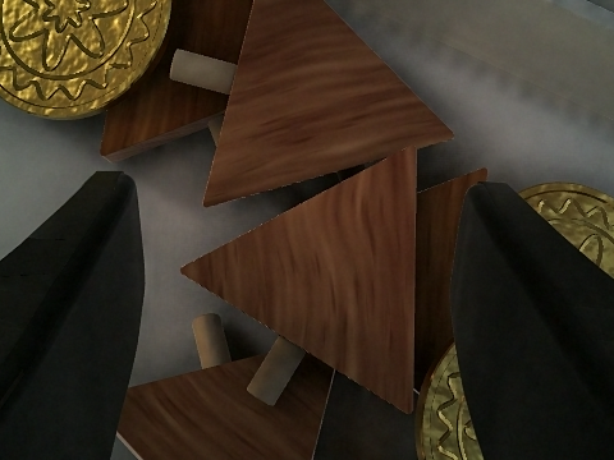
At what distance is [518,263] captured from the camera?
0.322ft

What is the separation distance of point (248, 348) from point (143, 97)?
48mm

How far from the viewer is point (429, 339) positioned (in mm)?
149

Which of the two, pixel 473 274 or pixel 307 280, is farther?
pixel 307 280

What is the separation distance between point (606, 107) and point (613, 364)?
3.71 inches

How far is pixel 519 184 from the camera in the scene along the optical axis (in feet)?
0.530

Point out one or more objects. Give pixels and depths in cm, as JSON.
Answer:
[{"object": "wooden triangle", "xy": [325, 105], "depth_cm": 14.3}]

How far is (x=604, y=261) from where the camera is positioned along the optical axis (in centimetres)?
15.3

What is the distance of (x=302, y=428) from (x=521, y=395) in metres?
0.054

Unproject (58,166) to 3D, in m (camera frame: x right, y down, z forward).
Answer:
(-0.045, -0.012, 0.158)

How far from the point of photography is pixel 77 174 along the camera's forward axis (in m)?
0.158

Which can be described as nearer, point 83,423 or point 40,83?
point 83,423

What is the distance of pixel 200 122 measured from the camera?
153 mm

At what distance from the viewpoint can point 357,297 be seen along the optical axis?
0.140 metres

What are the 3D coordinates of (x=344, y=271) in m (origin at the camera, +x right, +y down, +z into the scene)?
(0.006, 0.007, 0.140)

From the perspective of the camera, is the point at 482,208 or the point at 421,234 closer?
the point at 482,208

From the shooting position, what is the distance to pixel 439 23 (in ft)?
0.521
